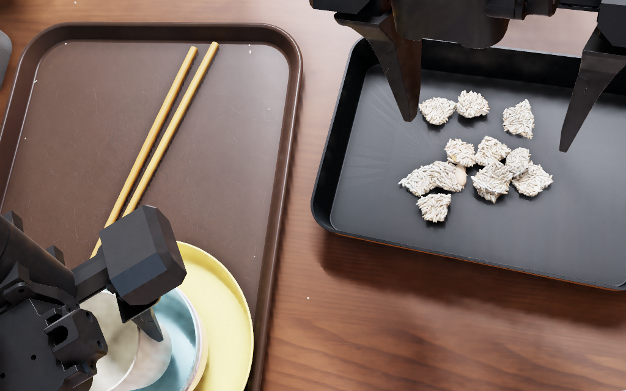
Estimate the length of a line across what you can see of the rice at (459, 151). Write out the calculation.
Real size ≈ 2.6 cm
Opposite edges: (445, 147), (474, 156)
Size in pixels = sqrt((474 - 445)^2 + (156 - 147)^2) = 30 px
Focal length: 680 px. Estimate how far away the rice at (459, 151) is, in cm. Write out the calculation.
Distance = focal length * real size / size in pixels = 680 * 2.6 / 30 = 58.9 cm
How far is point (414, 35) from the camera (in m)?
0.290
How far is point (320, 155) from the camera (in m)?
0.622
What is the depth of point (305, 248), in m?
0.599
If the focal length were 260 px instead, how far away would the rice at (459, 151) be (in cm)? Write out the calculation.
Distance = focal length * real size / size in pixels = 260 * 2.6 / 30 = 22.5 cm
